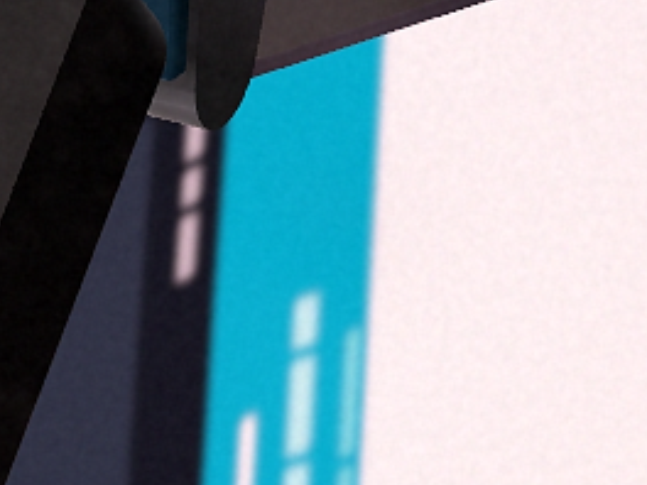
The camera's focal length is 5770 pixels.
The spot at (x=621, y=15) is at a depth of 549 millimeters.
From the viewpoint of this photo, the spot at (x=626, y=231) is 539 millimeters away.
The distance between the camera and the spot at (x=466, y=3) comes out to 565 millimeters.
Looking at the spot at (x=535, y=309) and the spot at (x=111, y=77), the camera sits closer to the spot at (x=111, y=77).
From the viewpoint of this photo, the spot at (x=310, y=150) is 573 millimeters away.
